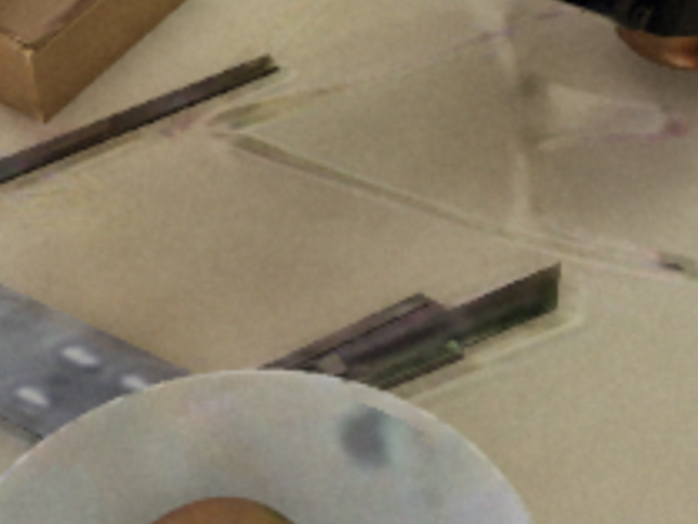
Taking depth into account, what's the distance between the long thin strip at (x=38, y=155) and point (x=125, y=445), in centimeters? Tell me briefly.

I'd say 17.7cm.

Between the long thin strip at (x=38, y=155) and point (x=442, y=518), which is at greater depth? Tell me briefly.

The long thin strip at (x=38, y=155) is further away.

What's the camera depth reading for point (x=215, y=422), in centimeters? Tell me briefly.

It's roughly 63.8cm from the lens.

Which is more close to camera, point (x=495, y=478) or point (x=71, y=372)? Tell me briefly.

Point (x=495, y=478), I think.

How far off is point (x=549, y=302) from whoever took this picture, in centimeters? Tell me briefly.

It's roughly 71.3cm from the lens.

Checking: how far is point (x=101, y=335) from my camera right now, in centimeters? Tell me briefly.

71.0cm, roughly.

